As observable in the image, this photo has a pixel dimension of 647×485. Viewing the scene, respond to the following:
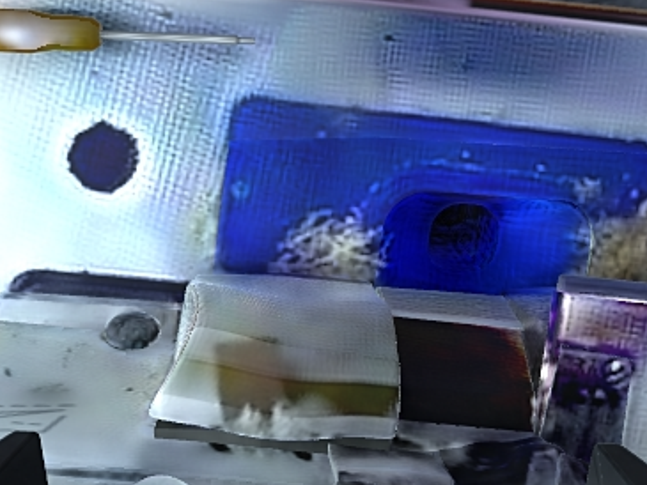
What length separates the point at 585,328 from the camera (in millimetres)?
296

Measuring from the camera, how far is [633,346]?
11.69 inches

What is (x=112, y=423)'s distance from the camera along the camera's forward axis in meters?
0.305

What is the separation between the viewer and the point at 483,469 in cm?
29.4

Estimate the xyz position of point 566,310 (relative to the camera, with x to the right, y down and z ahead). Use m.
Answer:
(0.073, 0.021, 0.294)

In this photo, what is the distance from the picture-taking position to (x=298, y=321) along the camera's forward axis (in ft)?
1.068

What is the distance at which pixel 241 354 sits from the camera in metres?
0.305

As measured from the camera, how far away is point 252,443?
0.298 m

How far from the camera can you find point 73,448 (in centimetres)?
28.8

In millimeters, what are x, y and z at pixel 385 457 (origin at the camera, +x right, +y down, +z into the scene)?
(19, 65, 293)

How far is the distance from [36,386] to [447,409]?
0.455 feet

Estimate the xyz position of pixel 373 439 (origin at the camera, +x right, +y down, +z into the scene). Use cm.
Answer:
(1.5, 6.1, 29.9)

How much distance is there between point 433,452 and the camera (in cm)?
30.9

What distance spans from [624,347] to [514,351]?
48 mm

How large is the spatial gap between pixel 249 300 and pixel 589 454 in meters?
0.122
